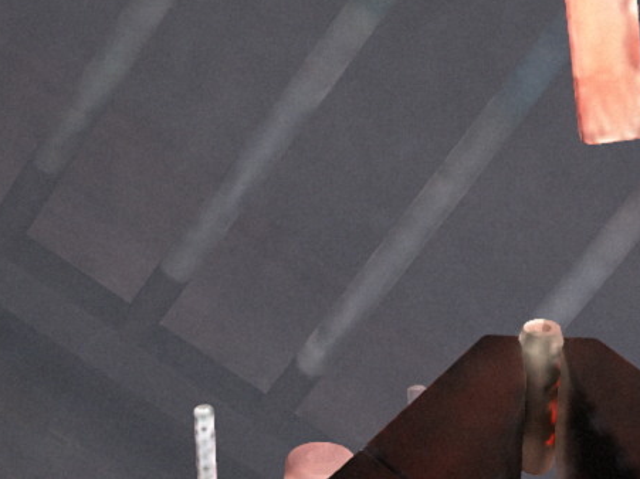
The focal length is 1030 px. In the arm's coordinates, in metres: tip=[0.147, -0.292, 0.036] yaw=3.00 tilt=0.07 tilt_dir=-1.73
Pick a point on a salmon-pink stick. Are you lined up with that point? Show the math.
Salmon-pink stick: at (602, 48)
Going straight down, the gripper lands at: (520, 272)
Error right in the picture ≈ 0.008 m
Error up in the picture ≈ 0.034 m
Picture right, in the arm's axes = (cos(yaw), sin(yaw)) = (cos(3.00), sin(3.00)) = (-0.990, 0.141)
Picture up, in the arm's axes = (-sin(yaw), cos(yaw)) = (-0.141, -0.990)
Move = error right × picture right + error up × picture up = 0.008 × (-0.990, 0.141) + 0.034 × (-0.141, -0.990) = (-0.013, -0.033) m
New position = tip + move = (0.147, -0.292) + (-0.013, -0.033) = (0.134, -0.325) m
Length of the move = √((-0.013)² + (-0.033)²) = 0.035 m
Lined up (within 0.02 m)? 0.035 ≥ 0.02, so no
